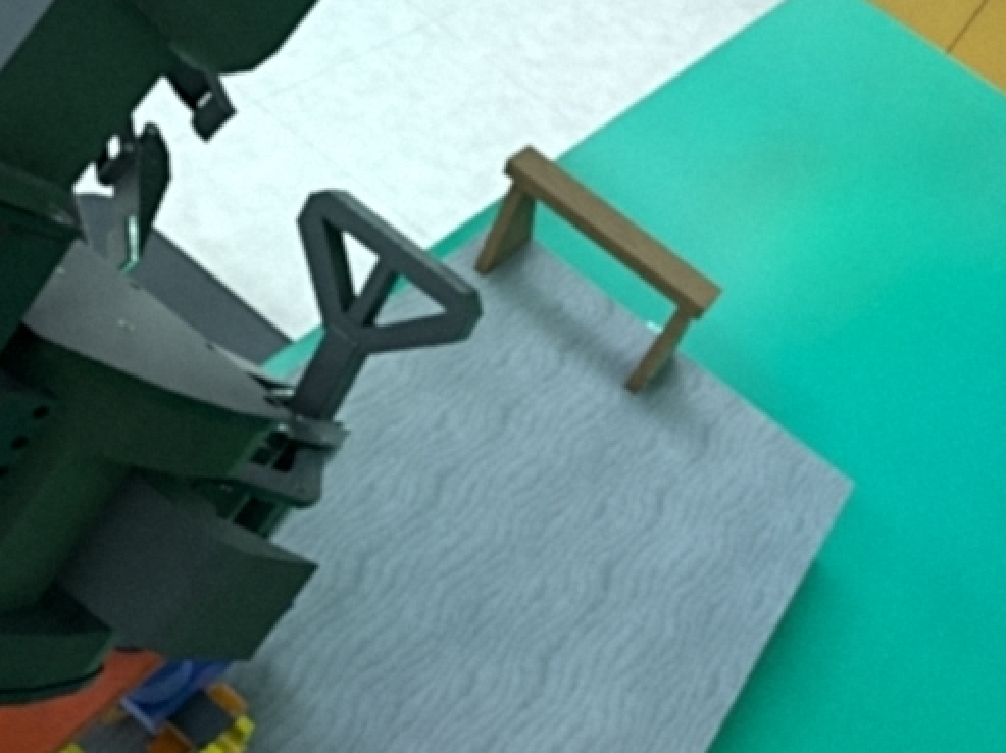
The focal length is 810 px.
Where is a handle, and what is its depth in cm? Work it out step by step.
Position in the image: (464, 309)
Opposite edges: (316, 304), (483, 313)
Apparent size = √((483 - 316)² + (313 - 304)²) = 167 px
Real size ≈ 5.4 cm
Distance from the camera = focal length × real size / apparent size = 810 × 5.4 / 167 = 26.2 cm
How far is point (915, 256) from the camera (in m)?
0.85
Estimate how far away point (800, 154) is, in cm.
88.5
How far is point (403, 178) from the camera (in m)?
1.82
